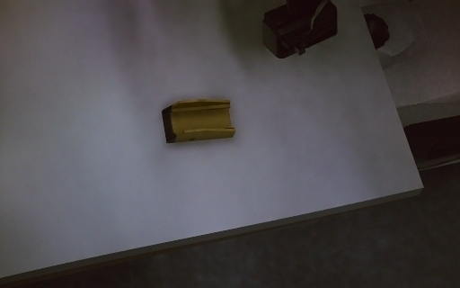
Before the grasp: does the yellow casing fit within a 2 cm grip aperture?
nope
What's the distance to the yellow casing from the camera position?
147 cm
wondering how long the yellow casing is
6 cm
